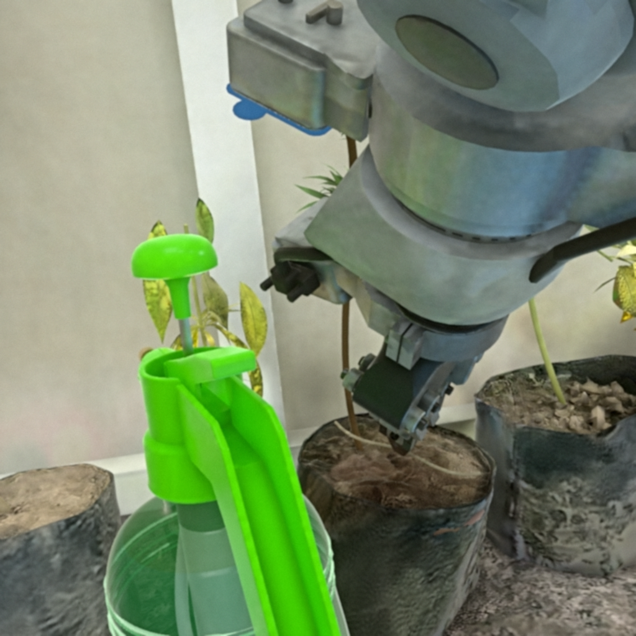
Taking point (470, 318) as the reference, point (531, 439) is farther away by 22 centimetres.
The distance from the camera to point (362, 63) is 20 centimetres.
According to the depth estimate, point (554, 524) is 45 centimetres from the camera.
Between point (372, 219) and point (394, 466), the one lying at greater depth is point (394, 466).
